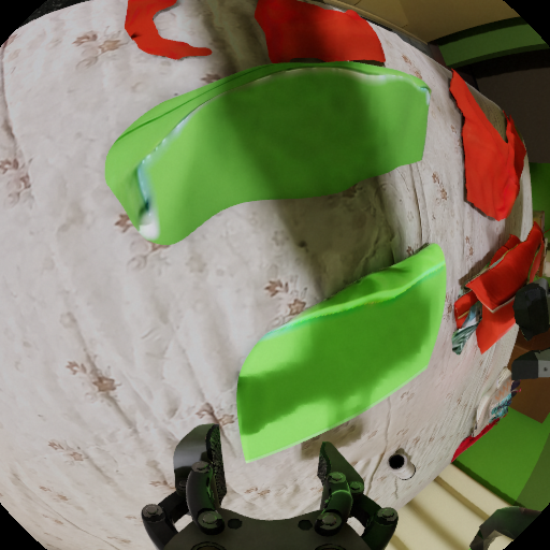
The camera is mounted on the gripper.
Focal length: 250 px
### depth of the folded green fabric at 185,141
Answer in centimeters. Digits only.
10.7

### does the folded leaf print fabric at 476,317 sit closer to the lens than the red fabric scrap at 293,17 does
no

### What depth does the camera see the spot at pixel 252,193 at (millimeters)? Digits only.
151

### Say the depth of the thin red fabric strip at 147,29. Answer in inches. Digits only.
3.7

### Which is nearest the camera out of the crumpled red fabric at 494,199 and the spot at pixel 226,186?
spot at pixel 226,186

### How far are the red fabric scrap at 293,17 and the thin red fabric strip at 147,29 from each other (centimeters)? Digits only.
11.6

